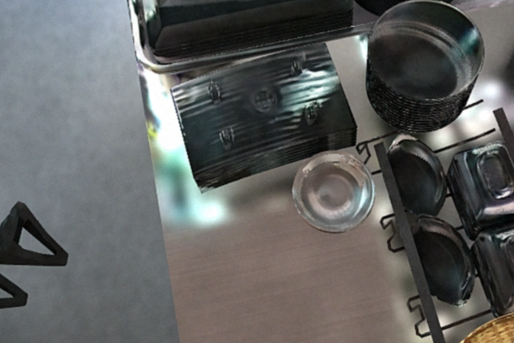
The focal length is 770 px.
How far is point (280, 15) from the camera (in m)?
1.02
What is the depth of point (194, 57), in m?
1.06
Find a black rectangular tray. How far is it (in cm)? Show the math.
Position in the image: (271, 101)
Endpoints: (181, 132), (340, 82)
Size in pixels = sqrt((340 - 181)^2 + (132 - 82)^2) = 167 px
Actual size: about 21.0 cm
Distance = focal length * actual size / size in pixels = 770 * 21.0 / 167 = 96.8 cm
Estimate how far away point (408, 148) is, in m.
1.00
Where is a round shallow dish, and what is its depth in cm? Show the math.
Position in the image: (341, 199)
Endpoints: (292, 190), (374, 190)
Size in pixels = 374 - 292 = 82 px
Actual size: about 10.2 cm
Distance = focal length * actual size / size in pixels = 770 * 10.2 / 82 = 95.8 cm
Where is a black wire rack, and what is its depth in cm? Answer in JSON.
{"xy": [436, 334], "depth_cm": 87.5}
